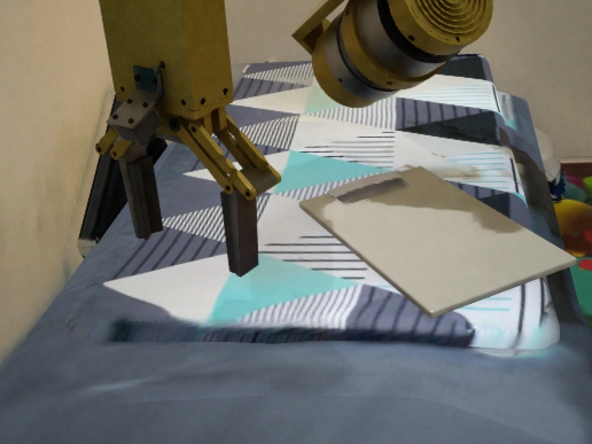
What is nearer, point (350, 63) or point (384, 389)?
point (350, 63)

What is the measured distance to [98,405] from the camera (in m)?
0.826

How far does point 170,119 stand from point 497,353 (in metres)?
0.451

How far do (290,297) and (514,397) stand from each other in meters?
0.266

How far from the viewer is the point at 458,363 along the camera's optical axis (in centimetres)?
81.4

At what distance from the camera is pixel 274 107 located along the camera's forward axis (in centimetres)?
145.1

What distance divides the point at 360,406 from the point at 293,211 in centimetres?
37.2

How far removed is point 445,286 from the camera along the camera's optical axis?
0.884 m

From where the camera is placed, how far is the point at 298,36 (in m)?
0.661

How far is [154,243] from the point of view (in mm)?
1039

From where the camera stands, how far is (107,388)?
837 millimetres

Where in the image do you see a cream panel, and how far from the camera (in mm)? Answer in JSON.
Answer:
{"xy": [405, 230], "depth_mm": 1001}

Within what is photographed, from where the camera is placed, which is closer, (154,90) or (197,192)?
(154,90)

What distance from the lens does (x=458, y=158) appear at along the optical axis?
1.195m

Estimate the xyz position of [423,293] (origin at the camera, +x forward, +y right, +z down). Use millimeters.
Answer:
(876, 138, 77)

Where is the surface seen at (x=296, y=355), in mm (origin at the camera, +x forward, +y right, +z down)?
(844, 1, 139)

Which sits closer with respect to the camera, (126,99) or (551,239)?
(126,99)

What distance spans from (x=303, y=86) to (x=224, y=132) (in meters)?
0.977
